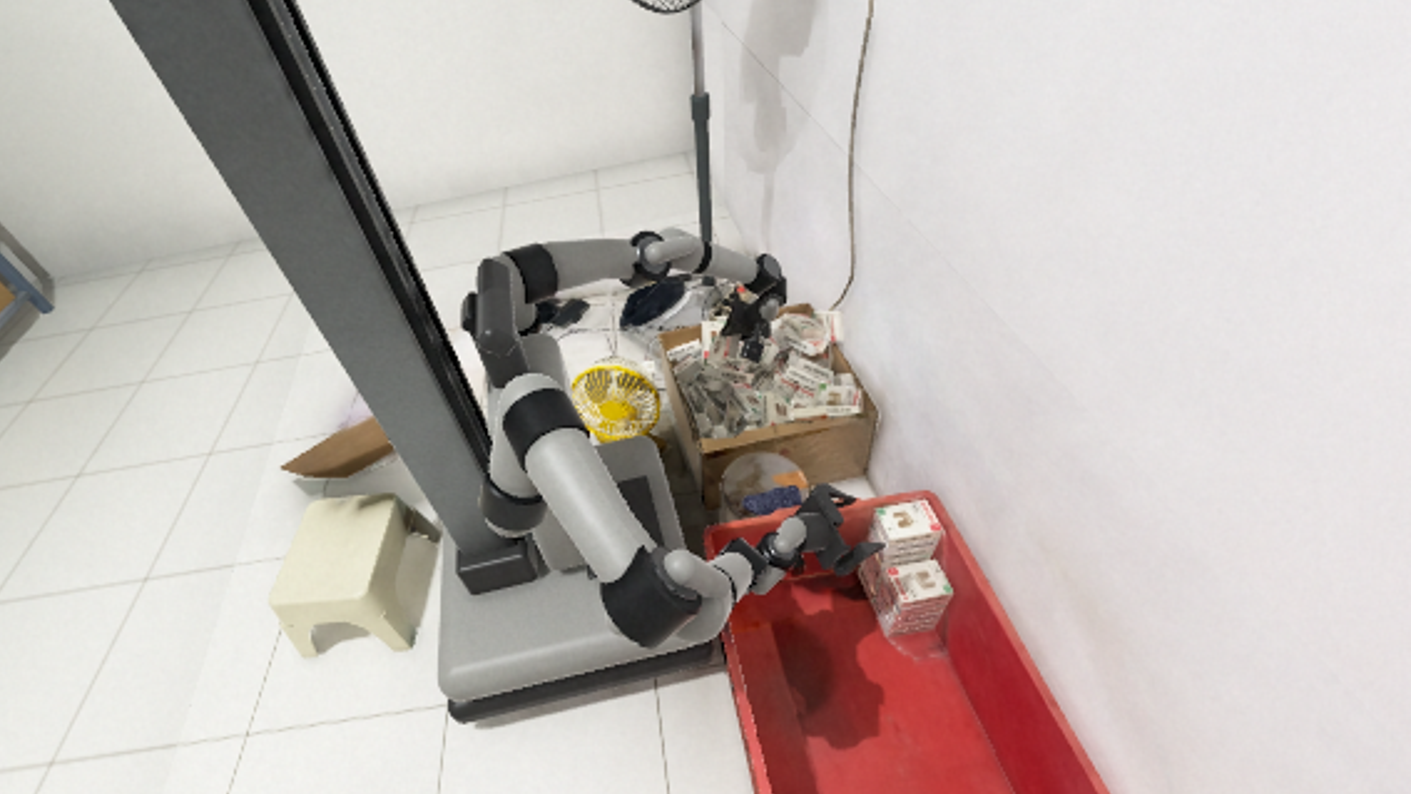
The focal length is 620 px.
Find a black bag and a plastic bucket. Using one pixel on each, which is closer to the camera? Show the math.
Black bag: at (655, 297), depth ≈ 186.5 cm
Plastic bucket: at (770, 469), depth ≈ 124.2 cm
Comparison: 124.2 < 186.5
Answer: plastic bucket
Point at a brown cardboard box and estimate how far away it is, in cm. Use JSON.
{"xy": [827, 454], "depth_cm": 133.5}
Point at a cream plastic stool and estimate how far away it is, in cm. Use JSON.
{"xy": [322, 578], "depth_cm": 120.6}
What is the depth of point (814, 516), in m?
0.94
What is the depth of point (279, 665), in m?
1.30
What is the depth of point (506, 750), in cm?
112.2
